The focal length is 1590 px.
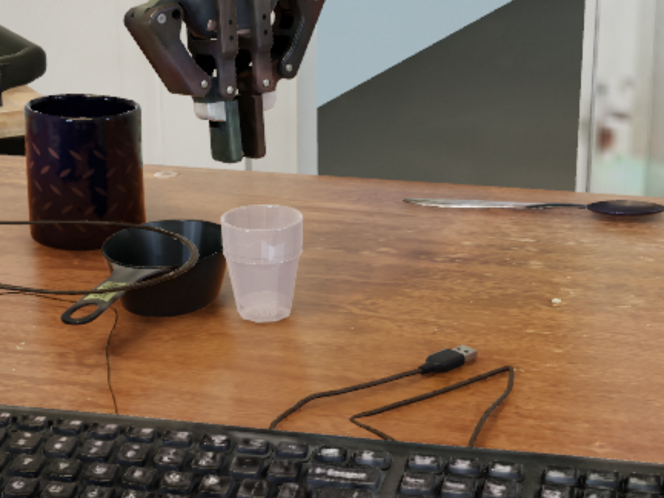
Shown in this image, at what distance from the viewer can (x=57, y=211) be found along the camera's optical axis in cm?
110.7

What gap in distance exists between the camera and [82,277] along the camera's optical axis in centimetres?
107.0

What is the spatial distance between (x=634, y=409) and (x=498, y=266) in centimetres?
23.1

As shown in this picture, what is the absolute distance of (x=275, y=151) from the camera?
2.768m

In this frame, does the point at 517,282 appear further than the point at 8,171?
No

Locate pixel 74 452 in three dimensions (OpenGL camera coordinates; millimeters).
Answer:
(-126, -100, -778)

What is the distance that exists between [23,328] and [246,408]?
0.187 m

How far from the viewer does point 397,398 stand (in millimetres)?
883

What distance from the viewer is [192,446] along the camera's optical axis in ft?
2.555

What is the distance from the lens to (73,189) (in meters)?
1.099

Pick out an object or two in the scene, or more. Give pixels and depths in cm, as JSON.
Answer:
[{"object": "utensil", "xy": [629, 206], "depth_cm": 117.8}, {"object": "translucent small cup", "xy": [269, 251], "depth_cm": 96.3}]

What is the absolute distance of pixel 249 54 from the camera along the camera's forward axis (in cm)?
95.1

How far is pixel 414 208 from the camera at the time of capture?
3.934 ft

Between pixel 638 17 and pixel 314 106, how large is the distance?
0.660 metres

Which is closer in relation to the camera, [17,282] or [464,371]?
[464,371]

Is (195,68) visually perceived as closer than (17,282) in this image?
Yes

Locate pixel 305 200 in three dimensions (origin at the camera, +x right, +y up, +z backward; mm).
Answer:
(-21, 37, -1221)

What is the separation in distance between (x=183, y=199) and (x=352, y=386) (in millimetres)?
384
